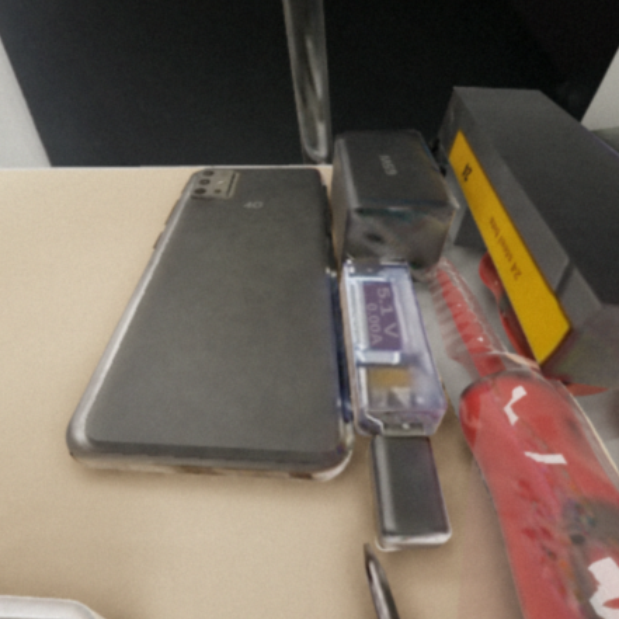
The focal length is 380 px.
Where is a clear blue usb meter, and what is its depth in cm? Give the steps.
Location: (407, 376)
Endpoints: (384, 258), (415, 550)
Span in pixels = sqrt((415 - 384)^2 + (550 - 258)^2) = 294 px
Physical span ≈ 8.6 cm
Depth = focal length * physical span / span in pixels = 380 * 8.6 / 294 = 11.1 cm
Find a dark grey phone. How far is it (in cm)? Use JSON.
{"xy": [214, 285], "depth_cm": 14.0}
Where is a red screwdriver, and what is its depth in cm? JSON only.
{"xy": [597, 588], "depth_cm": 6.0}
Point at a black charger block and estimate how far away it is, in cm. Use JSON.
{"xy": [378, 169], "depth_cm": 14.9}
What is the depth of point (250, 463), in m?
0.093
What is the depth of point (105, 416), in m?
0.101
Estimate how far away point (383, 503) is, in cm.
8.3
